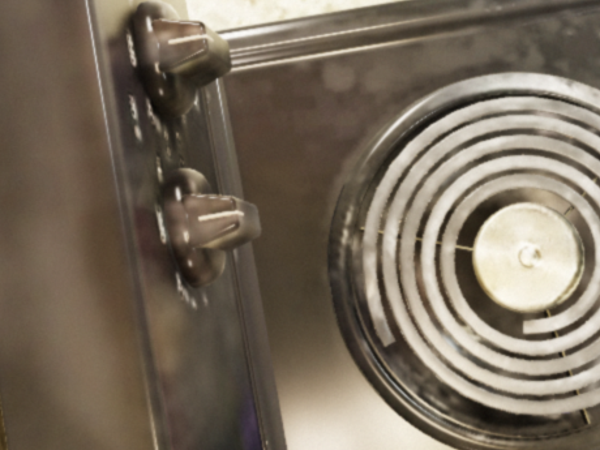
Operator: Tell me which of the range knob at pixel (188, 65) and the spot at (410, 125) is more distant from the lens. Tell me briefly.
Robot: The spot at (410, 125) is deeper.
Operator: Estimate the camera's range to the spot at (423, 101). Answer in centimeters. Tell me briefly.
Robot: Around 79.7 centimeters.
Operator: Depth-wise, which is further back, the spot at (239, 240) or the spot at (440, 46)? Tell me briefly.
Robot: The spot at (440, 46), by depth.
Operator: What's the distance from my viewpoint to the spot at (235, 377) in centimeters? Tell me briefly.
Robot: I'd say 59.8 centimeters.
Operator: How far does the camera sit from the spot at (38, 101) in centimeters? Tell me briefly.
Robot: Depth: 50.3 centimeters.
